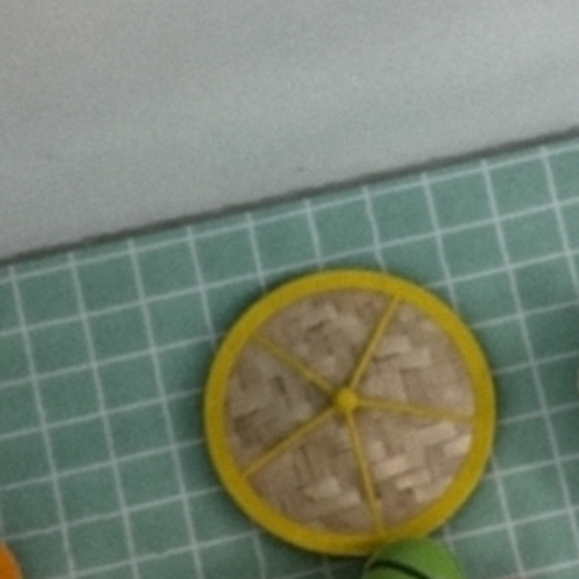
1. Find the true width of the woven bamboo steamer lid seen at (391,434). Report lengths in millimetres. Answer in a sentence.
The real-world width of the woven bamboo steamer lid seen at (391,434) is close to 218 millimeters.
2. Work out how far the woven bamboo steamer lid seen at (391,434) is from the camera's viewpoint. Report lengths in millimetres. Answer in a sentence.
The distance from the camera to the woven bamboo steamer lid seen at (391,434) comes out to 1065 millimeters.
